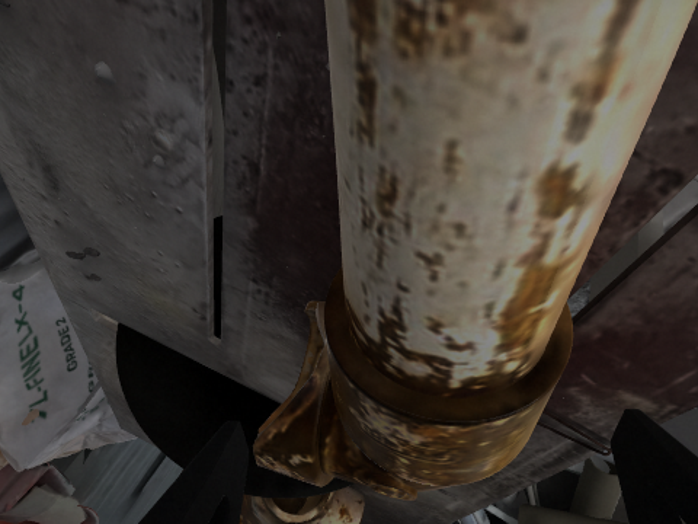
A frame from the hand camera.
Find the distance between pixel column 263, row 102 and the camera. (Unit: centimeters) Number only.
20.7
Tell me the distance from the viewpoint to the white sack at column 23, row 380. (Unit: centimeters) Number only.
84.2
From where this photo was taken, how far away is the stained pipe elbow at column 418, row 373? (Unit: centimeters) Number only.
14.3
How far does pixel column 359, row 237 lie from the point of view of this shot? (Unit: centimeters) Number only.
12.2
